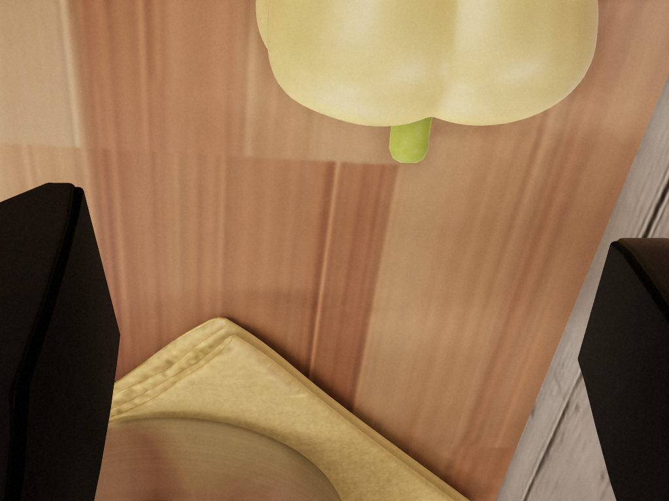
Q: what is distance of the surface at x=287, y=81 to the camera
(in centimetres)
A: 9.8 centimetres.
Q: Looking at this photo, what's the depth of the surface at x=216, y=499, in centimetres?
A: 16.4 centimetres.
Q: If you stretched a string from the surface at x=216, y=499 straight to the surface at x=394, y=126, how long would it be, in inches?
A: 3.6 inches.
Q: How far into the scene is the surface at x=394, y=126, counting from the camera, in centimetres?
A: 11.8 centimetres.
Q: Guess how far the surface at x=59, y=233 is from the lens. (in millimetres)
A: 71 millimetres.
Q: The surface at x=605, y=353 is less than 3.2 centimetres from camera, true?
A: No.
